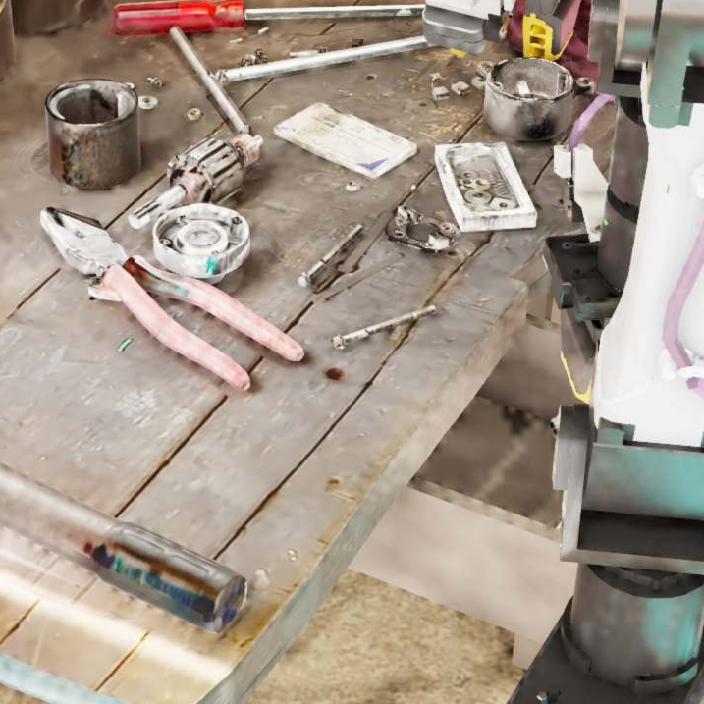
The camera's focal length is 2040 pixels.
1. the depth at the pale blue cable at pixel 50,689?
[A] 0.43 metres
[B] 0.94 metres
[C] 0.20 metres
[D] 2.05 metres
B
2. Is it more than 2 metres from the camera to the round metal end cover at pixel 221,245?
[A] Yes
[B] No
B
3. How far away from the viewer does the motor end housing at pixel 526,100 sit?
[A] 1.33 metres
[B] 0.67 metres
A
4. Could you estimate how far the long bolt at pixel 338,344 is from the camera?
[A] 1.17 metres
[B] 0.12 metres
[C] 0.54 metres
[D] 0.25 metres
A
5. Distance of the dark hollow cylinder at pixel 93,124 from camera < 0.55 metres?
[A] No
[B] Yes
A
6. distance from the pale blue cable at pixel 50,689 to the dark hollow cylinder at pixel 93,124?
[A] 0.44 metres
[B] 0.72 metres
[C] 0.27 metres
A
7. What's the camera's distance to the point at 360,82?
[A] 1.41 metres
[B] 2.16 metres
A
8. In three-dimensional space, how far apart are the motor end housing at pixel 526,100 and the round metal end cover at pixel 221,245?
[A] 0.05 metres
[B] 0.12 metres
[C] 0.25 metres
C
